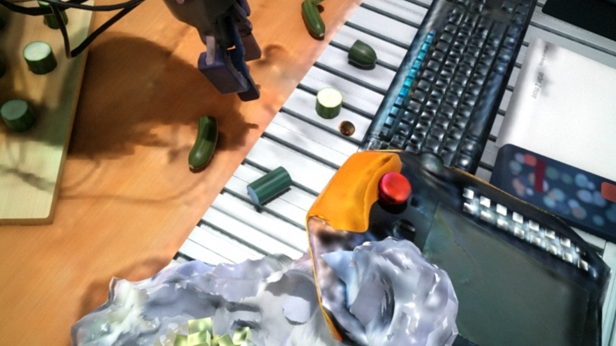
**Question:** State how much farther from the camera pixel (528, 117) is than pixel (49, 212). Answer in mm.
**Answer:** by 137 millimeters

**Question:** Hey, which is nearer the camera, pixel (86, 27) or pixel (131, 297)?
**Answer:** Pixel (131, 297) sits closer.

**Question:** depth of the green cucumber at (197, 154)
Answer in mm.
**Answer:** 642 millimeters or so.

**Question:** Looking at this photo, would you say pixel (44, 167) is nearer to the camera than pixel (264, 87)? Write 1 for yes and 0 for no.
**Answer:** 1

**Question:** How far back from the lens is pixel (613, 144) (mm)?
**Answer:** Looks like 720 millimeters.

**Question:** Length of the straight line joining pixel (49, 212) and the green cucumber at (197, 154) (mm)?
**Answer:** Around 165 millimeters, point to point.

